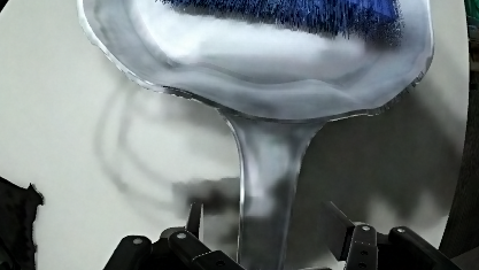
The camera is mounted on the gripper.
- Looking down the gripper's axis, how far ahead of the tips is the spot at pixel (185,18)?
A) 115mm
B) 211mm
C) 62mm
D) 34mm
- D) 34mm
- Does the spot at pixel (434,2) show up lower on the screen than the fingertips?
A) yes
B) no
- B) no
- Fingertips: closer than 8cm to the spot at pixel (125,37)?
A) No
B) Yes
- A) No
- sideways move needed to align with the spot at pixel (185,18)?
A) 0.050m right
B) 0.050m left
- B) 0.050m left
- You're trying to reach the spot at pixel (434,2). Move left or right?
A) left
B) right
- B) right
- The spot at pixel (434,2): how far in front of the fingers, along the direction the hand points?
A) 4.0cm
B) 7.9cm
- A) 4.0cm
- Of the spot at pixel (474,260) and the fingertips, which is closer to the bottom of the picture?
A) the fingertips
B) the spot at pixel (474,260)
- B) the spot at pixel (474,260)
